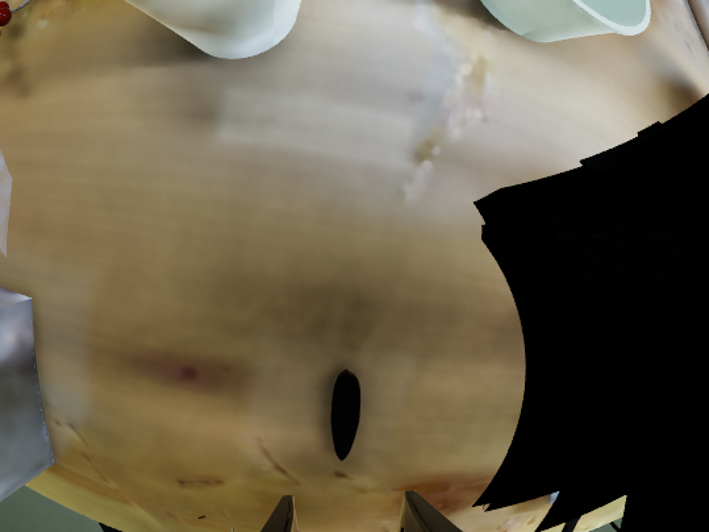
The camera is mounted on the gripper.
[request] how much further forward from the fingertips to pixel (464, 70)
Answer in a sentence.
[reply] In the gripper's forward direction, the gap from the tips to pixel (464, 70) measures 4.9 cm.
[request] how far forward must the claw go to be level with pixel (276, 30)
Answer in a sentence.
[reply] To be level with pixel (276, 30), the gripper must still advance 3.3 cm.
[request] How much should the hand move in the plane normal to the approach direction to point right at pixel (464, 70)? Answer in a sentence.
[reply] The alignment correction needed for pixel (464, 70) in gripper coordinates is 5.2 cm right and 15.3 cm up.
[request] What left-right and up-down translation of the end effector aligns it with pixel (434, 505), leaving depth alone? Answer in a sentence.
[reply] Lining up the fingers on pixel (434, 505) means moving them 5.9 cm right and 6.8 cm down.
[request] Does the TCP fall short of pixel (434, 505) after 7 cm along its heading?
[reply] no
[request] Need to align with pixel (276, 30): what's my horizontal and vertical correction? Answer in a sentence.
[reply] For the TCP to aim directly at pixel (276, 30), the required in-plane correction is 2.3 cm left and 15.7 cm up.
